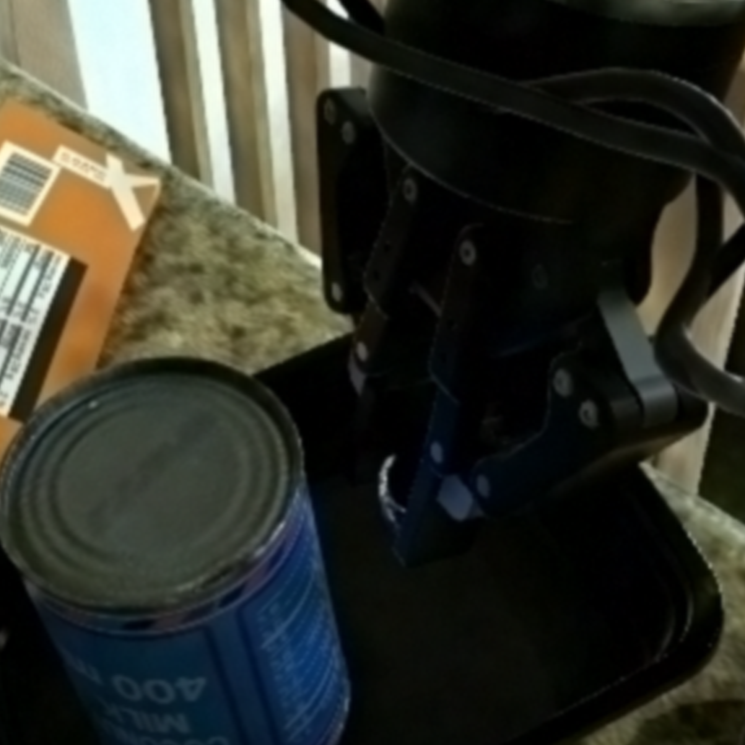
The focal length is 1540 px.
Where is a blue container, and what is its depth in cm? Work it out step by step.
Pixel: (151, 559)
Edges: (57, 650), (313, 523)
Apparent span = √((313 - 57)² + (650 - 523)²) = 286 px
Physical span ≈ 7.0 cm
Distance from the camera = focal length × physical span / apparent span = 1540 × 7.0 / 286 = 37.7 cm
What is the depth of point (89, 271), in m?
0.55
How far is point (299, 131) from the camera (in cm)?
77.8
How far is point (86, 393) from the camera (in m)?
0.39
